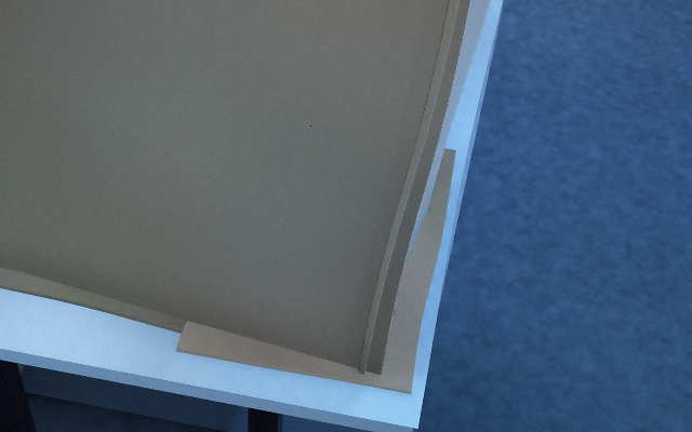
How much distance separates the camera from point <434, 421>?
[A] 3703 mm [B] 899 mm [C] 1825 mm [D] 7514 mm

C

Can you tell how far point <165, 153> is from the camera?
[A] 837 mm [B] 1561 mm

A

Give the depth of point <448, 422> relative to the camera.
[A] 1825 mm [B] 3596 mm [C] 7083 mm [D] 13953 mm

A

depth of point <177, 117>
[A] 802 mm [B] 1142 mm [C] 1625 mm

A

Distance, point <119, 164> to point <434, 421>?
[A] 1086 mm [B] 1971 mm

A

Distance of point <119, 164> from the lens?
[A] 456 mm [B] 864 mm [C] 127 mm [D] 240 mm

B

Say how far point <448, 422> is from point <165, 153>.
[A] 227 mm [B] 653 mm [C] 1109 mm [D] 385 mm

C

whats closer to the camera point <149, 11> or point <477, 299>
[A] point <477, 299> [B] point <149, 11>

B

